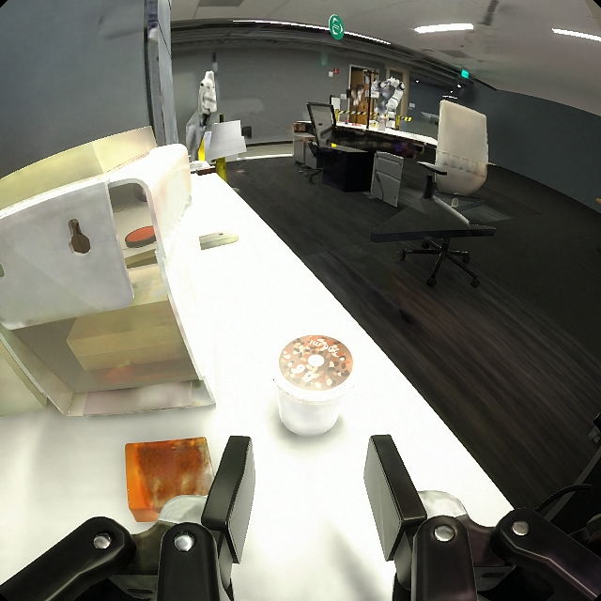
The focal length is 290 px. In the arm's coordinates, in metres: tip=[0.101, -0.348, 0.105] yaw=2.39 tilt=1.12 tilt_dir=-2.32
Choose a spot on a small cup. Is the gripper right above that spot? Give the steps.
Small cup: at (311, 361)
Where the gripper would land: (307, 495)
Offset right in the image ≈ 0.002 m
Offset up in the image ≈ 0.055 m
Image right, in the arm's axes = (cos(yaw), sin(yaw)) = (cos(2.39), sin(2.39)) = (-0.731, 0.683)
Image up, in the arm's axes = (-sin(yaw), cos(yaw)) = (-0.683, -0.731)
Move = offset right × image right + offset up × image up = 0.002 × (-0.731, 0.683) + 0.055 × (-0.683, -0.731) = (-0.039, -0.039) m
Target = tip + move = (0.101, -0.348) + (-0.039, -0.039) = (0.062, -0.387) m
Length of the move = √((-0.039)² + (-0.039)²) = 0.055 m
Lined up (within 0.02 m)? 0.055 ≥ 0.02, so no
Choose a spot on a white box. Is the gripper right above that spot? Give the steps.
White box: at (136, 362)
Where the gripper would land: (307, 495)
Offset right in the image ≈ -0.101 m
Offset up in the image ≈ 0.059 m
Image right, in the arm's axes = (cos(yaw), sin(yaw)) = (cos(2.39), sin(2.39)) = (-0.731, 0.683)
Image up, in the arm's axes = (-sin(yaw), cos(yaw)) = (-0.683, -0.731)
Move = offset right × image right + offset up × image up = -0.101 × (-0.731, 0.683) + 0.059 × (-0.683, -0.731) = (0.034, -0.112) m
Target = tip + move = (0.101, -0.348) + (0.034, -0.112) = (0.135, -0.460) m
Length of the move = √(0.034² + (-0.112)²) = 0.117 m
Lined up (within 0.02 m)? 0.117 ≥ 0.02, so no
